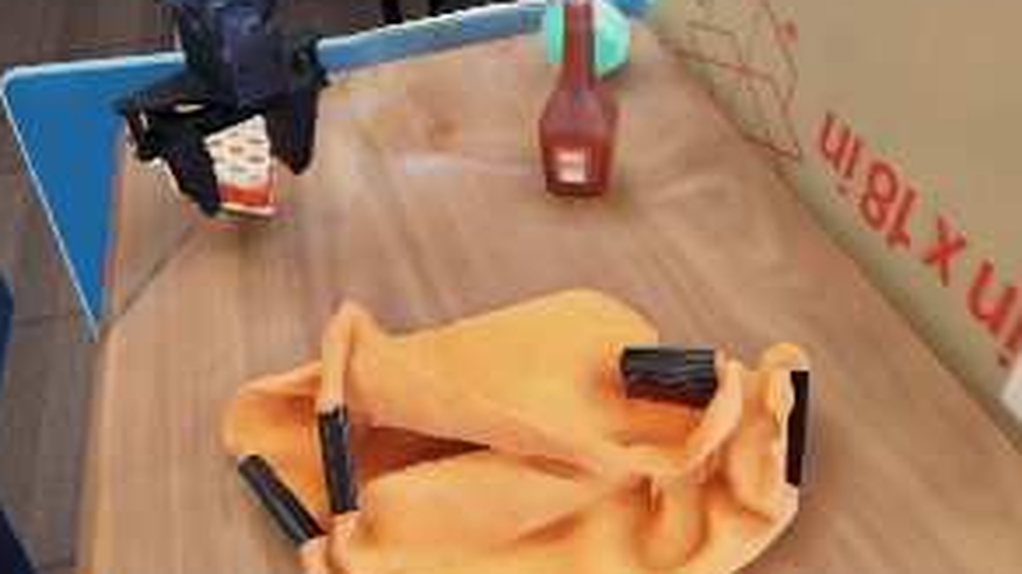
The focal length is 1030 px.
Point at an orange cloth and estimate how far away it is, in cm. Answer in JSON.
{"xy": [691, 449], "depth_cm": 34.8}
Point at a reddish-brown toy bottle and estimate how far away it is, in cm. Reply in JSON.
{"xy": [568, 120], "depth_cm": 49.1}
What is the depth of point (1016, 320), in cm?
37.5
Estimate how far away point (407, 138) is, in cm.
57.9
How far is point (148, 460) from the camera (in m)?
0.403
